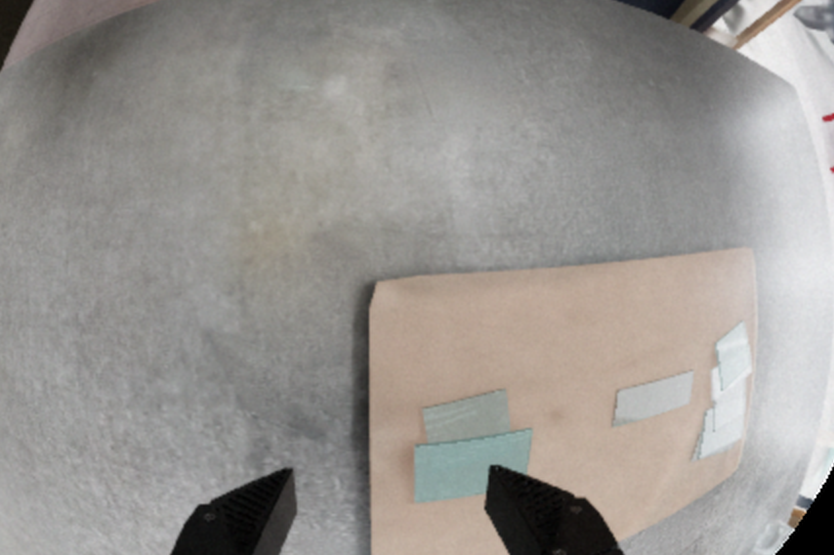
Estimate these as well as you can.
gripper translation to the glass pane located at <737, 358> (cm; count right and down and forward as positive) = 30.5, -1.9, 2.5
jaw tips to the flat rectangular board located at <448, 546> forward along the gripper's pointing direction (cm) = 2.8
forward distance from the gripper tips along the tool axis to the rectangular glass tile located at <469, 460> (cm) = 2.2
